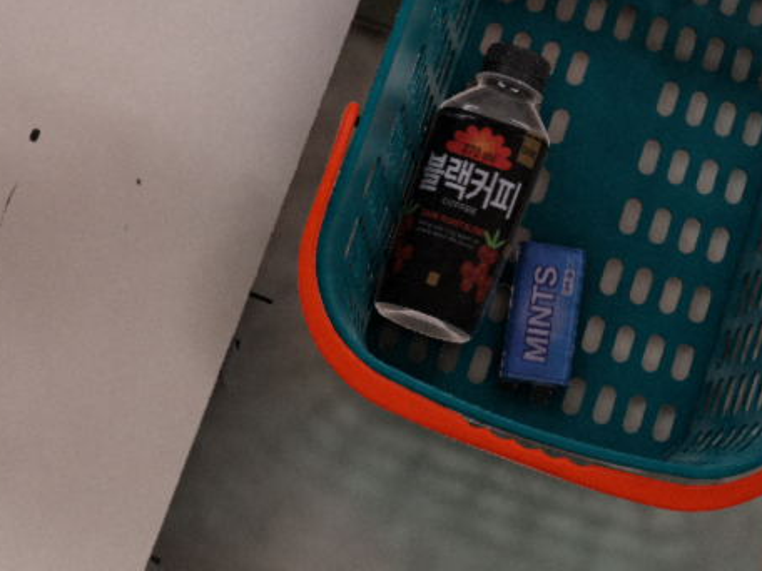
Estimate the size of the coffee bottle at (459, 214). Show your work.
Actual size ≈ 15.1 cm
Opposite edges: (414, 330), (514, 78)
Size in the image = sqrt((514 - 414)^2 + (330 - 78)^2) = 271 px
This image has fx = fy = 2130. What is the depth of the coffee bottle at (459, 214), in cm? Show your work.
Distance = focal length * actual size / size in the image = 2130 * 15.1 / 271 = 118.7 cm
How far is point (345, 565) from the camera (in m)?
1.166
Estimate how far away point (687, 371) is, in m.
1.217
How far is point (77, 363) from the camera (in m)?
1.035
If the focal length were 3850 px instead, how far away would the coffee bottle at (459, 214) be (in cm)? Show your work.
Distance = focal length * actual size / size in the image = 3850 * 15.1 / 271 = 214.5 cm
